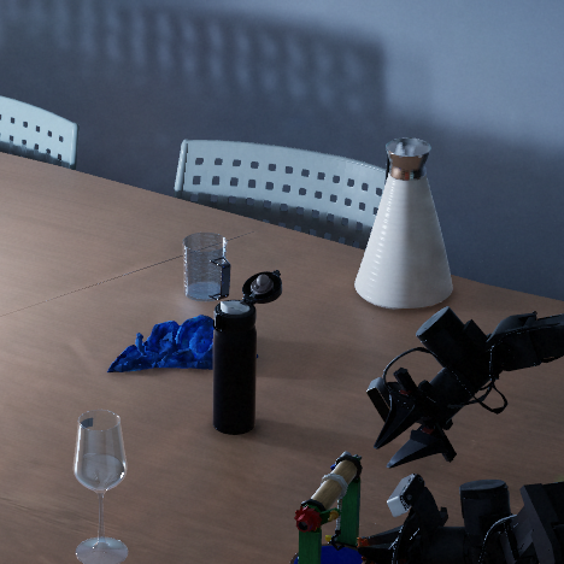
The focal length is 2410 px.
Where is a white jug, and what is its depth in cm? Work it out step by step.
Pixel: (406, 224)
Endpoints: (385, 170), (407, 309)
Apparent span = √((407 − 385)² + (309 − 170)²) = 141 px
True span ≈ 25.1 cm
Depth = focal length × true span / apparent span = 2410 × 25.1 / 141 = 429.0 cm
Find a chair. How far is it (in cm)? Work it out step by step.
Pixel: (360, 174)
Endpoints: (179, 154), (373, 208)
Apparent span = √((373 − 179)² + (208 − 154)²) = 201 px
True span ≈ 37.7 cm
Depth = focal length × true span / apparent span = 2410 × 37.7 / 201 = 452.0 cm
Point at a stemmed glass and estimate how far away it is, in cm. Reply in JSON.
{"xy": [99, 426], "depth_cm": 340.7}
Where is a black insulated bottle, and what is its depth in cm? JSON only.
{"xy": [227, 394], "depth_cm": 371.2}
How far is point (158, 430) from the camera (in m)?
3.77
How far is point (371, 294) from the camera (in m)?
4.09
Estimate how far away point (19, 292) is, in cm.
419.2
